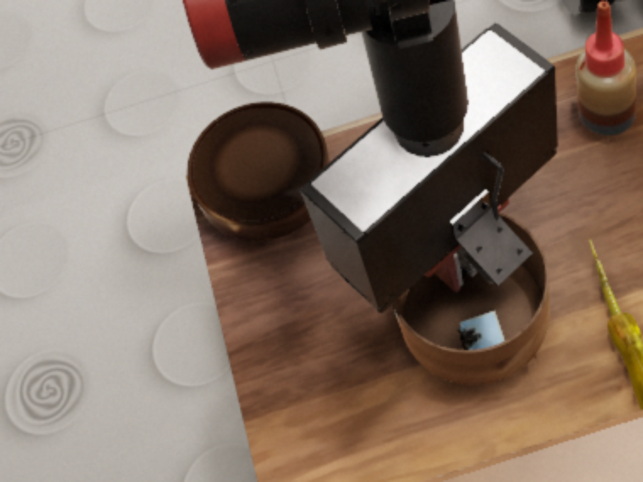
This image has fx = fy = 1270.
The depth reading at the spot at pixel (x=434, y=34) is 54 cm.
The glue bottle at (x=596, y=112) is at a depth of 84 cm.
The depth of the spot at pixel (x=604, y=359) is 80 cm.
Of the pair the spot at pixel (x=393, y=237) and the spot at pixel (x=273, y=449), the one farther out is the spot at pixel (x=273, y=449).
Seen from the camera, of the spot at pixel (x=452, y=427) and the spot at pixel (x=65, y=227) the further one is the spot at pixel (x=65, y=227).
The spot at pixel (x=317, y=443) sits 81 cm from the camera.
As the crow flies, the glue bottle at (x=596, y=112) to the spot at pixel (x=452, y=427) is 23 cm.
